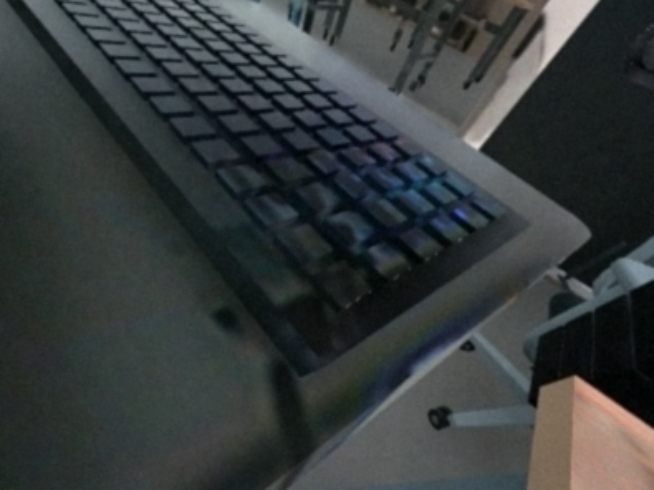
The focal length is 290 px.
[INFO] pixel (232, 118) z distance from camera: 6 in
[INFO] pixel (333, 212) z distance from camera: 5 in
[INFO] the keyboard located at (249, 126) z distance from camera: 6 in
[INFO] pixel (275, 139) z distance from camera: 6 in
